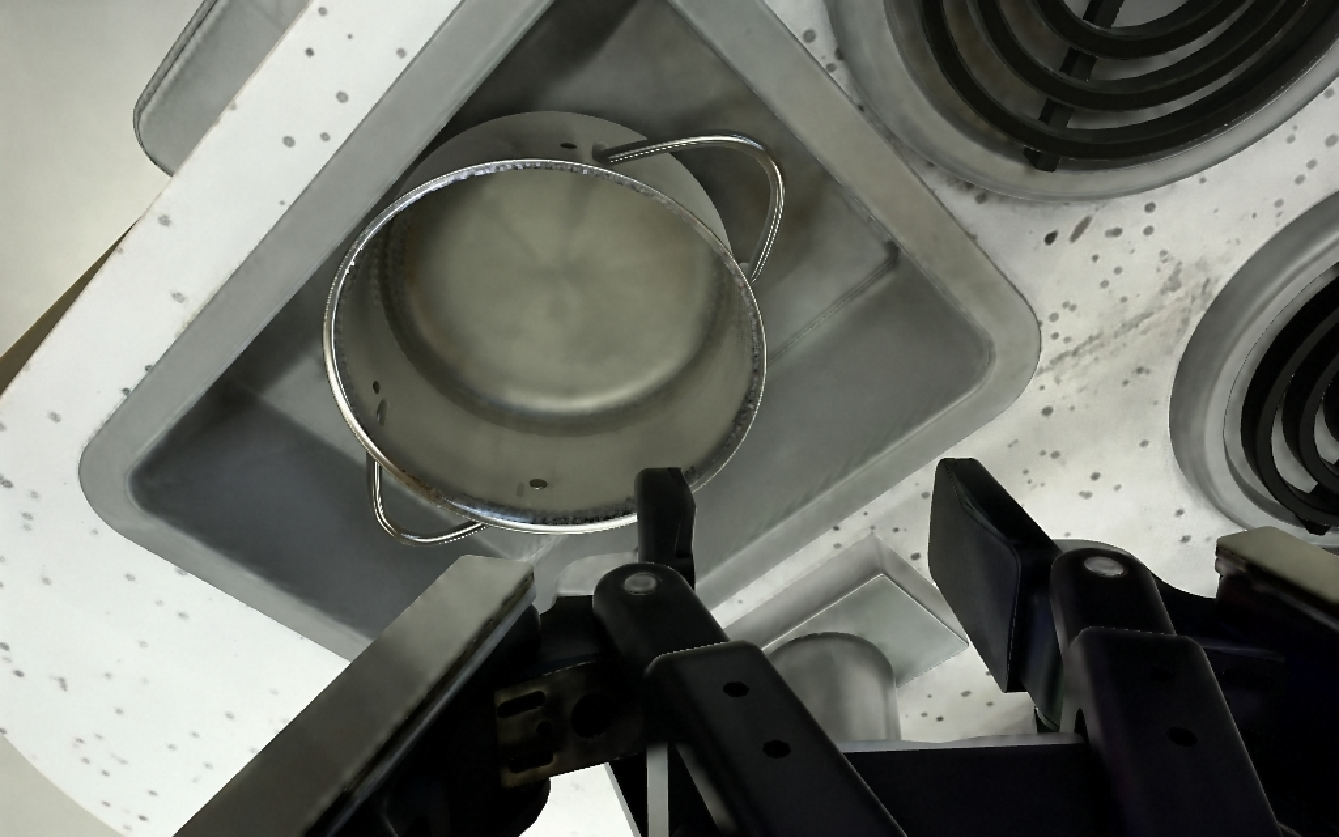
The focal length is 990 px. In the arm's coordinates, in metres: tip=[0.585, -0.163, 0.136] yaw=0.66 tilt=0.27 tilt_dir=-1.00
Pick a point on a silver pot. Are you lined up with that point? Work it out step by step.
Silver pot: pixel (494, 357)
Spot straight below the gripper: (730, 137)
Gap right in the picture ≈ -0.083 m
Gap up in the picture ≈ -0.080 m
Picture right, in the arm's axes = (cos(yaw), sin(yaw)) = (cos(0.66), sin(0.66)) = (0.790, 0.613)
Picture up, in the arm's axes = (-sin(yaw), cos(yaw)) = (-0.613, 0.790)
Move = gap right × picture right + gap up × picture up = -0.083 × (0.790, 0.613) + (-0.080) × (-0.613, 0.790) = (-0.017, -0.114) m
New position = tip + move = (0.585, -0.163) + (-0.017, -0.114) = (0.568, -0.277) m
Distance to move = √((-0.017)² + (-0.114)²) = 0.115 m
Lined up (within 0.02 m)? 0.115 ≥ 0.02, so no
